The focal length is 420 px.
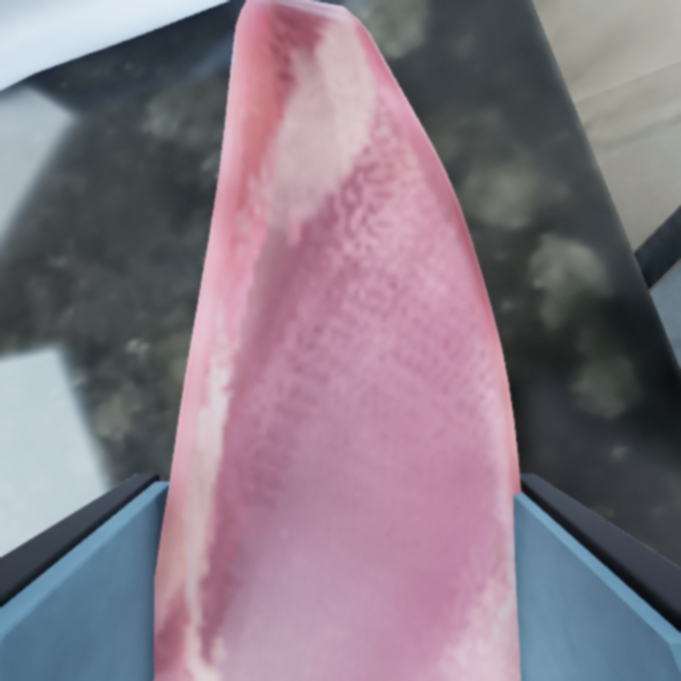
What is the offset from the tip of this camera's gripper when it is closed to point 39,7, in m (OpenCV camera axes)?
(-0.072, -0.120, 0.027)

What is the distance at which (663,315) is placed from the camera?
1.551 feet

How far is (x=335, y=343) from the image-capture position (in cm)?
6.5

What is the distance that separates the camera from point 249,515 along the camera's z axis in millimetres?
65

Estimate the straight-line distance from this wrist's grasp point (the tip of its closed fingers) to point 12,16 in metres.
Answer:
0.145

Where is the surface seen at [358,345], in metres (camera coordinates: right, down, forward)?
(0.003, 0.001, 0.065)

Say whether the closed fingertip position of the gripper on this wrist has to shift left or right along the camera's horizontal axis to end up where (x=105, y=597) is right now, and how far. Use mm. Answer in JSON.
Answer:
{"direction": "left", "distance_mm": 28}

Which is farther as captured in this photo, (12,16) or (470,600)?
(12,16)

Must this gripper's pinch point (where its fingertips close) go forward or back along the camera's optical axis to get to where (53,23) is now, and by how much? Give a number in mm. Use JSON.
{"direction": "forward", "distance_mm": 30}

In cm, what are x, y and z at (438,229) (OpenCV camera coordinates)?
(1.6, -1.8, 6.8)

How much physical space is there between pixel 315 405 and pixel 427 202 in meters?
0.037

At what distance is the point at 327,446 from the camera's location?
0.065 m

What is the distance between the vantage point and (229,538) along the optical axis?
0.214 ft

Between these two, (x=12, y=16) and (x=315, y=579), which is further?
(x=12, y=16)

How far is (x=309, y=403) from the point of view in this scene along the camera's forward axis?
0.212 feet

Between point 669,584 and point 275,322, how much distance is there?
0.055 meters

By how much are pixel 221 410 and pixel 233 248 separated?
2.4 cm

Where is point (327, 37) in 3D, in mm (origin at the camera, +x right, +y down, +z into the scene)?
(-2, -46, 63)

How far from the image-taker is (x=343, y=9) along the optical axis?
0.221ft

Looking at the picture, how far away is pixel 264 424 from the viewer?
6.4 centimetres

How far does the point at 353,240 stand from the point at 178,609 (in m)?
0.063

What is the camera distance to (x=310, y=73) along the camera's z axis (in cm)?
6.2

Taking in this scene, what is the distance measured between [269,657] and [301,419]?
0.121 ft

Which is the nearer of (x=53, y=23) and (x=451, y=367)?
(x=451, y=367)

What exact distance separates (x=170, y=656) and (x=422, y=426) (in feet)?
0.174
